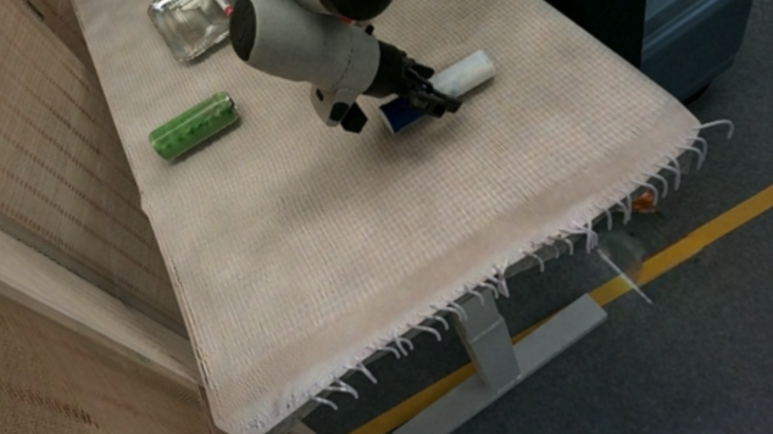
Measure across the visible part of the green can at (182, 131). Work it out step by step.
Real span ≈ 15.0 cm
Edges: (154, 149), (233, 102)
Apparent span = √((233 − 154)² + (149 − 102)²) = 92 px
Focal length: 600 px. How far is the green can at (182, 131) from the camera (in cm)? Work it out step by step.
Distance = focal length × real span ÷ apparent span = 600 × 15.0 ÷ 92 = 97.8 cm
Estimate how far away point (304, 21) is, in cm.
69.2
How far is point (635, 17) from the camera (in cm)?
118.6
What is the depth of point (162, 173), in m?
1.016
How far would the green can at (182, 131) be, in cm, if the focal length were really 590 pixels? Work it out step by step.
Distance = focal length × real span ÷ apparent span = 590 × 15.0 ÷ 92 = 96.2 cm
